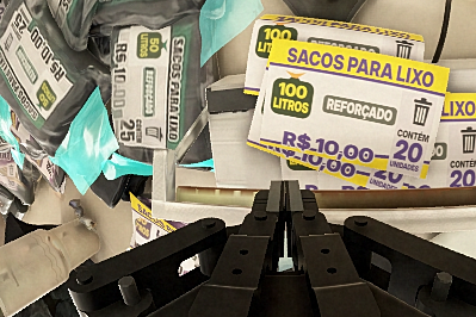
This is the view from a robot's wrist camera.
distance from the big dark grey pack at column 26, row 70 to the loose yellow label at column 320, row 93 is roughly 36.8 cm
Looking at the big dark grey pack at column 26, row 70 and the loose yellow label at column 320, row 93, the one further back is the big dark grey pack.
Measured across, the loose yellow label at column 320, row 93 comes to 9.1 cm.
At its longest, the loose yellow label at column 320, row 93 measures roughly 14.6 cm.
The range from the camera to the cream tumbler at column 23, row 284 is 30.5 cm.
